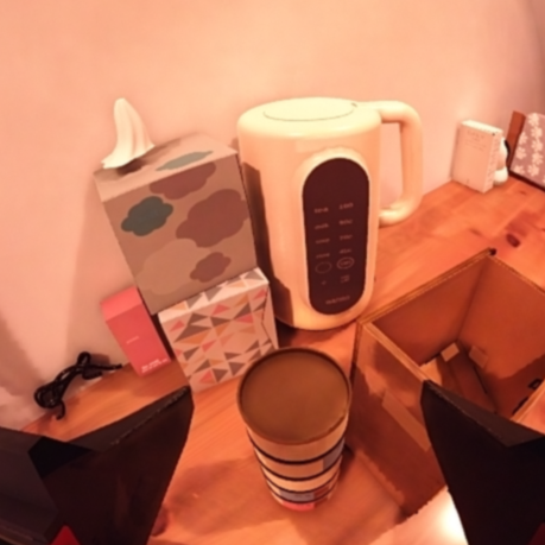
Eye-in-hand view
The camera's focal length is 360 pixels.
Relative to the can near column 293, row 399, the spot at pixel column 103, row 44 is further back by 0.058 metres.
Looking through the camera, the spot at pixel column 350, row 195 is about 0.318 metres away.
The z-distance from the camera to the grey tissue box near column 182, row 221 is 0.295 metres.
